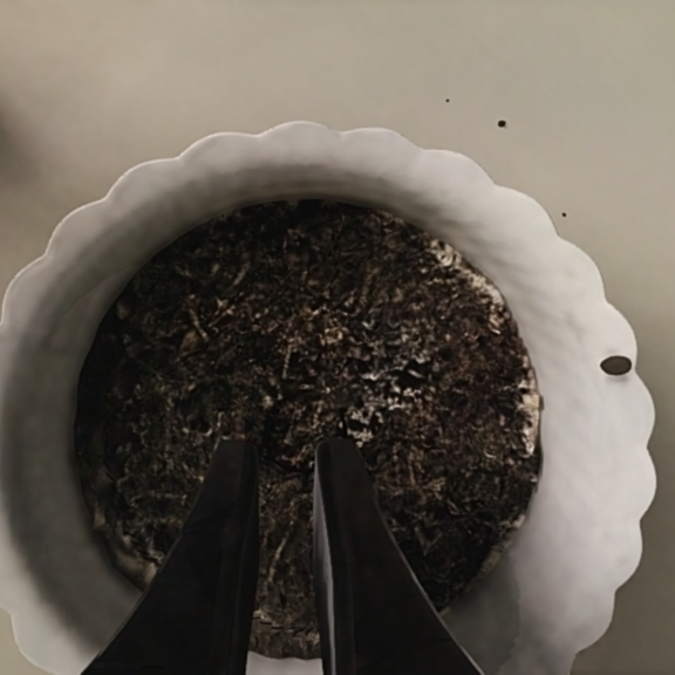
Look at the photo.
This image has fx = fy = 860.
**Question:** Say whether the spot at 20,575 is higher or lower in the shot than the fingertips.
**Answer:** In the shot, the spot at 20,575 appears lower than the fingertips.

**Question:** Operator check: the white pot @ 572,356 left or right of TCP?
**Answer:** Right.

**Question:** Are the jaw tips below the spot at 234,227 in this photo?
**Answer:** Yes.

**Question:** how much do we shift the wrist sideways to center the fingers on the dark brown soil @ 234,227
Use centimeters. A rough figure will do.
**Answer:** Left 1 centimeter.

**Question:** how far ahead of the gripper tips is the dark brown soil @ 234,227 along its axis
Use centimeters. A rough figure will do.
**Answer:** 5 centimeters.

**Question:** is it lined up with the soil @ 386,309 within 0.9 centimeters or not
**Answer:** No.

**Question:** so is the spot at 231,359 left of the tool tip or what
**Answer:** Yes.

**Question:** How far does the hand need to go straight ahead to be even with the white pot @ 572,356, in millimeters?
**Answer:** 22 millimeters.

